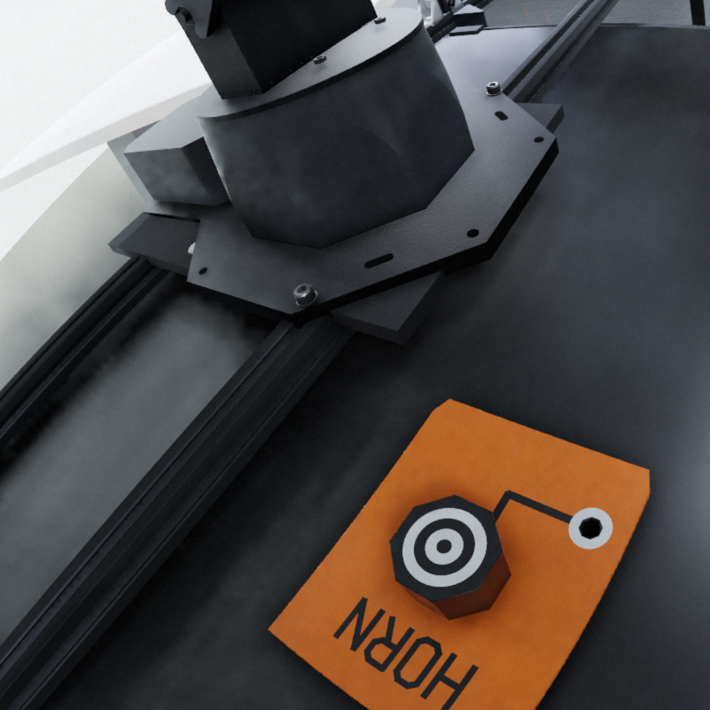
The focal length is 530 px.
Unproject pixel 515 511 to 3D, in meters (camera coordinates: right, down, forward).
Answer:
(0.048, 0.048, 0.151)

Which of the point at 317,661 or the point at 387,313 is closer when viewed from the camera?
the point at 317,661

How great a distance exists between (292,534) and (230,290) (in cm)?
12.0

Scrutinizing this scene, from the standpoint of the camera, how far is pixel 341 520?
0.180 meters

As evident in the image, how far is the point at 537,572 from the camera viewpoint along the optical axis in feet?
0.448

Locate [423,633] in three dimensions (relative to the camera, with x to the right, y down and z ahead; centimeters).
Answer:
(1.9, 7.9, 13.7)

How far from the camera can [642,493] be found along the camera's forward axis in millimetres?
138

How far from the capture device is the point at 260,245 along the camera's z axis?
10.43 inches

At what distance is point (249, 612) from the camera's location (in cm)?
16.7

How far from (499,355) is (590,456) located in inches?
2.40

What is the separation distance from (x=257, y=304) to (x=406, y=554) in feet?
0.446

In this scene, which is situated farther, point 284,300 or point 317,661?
point 284,300

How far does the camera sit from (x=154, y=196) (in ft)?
1.215

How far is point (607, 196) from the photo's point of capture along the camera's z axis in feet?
0.781

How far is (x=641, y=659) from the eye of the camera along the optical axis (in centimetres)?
11.5

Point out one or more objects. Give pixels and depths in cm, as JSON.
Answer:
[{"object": "horn panel", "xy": [495, 585], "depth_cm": 13.0}]

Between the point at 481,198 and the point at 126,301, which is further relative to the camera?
the point at 126,301

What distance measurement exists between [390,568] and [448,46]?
1.602ft
